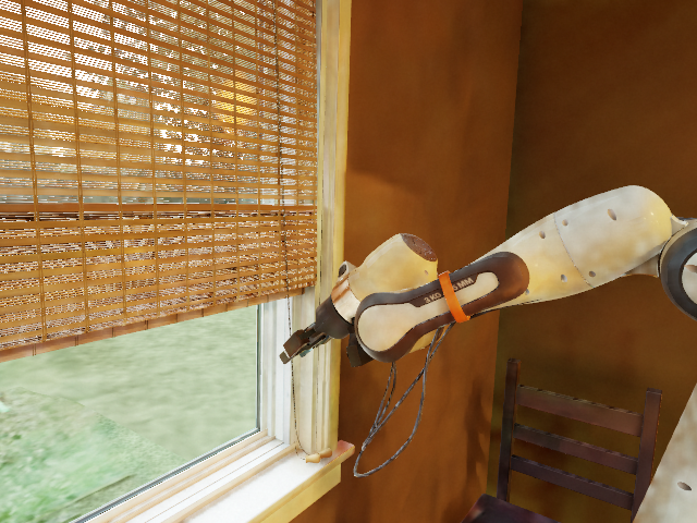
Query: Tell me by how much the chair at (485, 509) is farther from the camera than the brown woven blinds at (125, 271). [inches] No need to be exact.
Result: 40 inches
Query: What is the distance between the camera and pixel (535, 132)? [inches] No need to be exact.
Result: 74 inches
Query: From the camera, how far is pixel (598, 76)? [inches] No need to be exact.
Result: 69 inches
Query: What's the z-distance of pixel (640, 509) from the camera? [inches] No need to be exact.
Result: 23 inches
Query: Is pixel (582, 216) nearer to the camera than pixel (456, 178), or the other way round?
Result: Pixel (582, 216)
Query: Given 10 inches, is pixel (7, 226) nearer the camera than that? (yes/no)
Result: No
